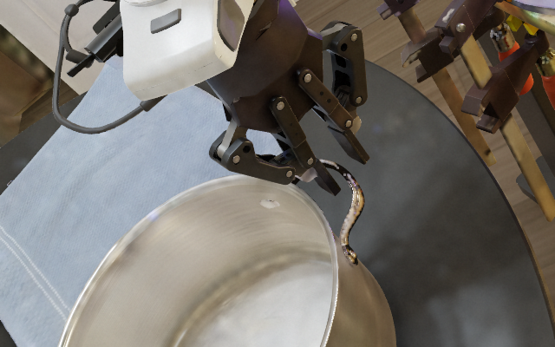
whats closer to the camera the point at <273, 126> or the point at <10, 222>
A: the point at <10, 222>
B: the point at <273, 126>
B
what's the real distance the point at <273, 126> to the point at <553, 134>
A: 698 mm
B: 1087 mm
A
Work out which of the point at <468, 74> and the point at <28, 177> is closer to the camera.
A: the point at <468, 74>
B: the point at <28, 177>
B
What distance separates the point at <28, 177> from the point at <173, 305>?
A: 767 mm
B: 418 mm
B
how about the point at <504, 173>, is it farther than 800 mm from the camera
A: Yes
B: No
A
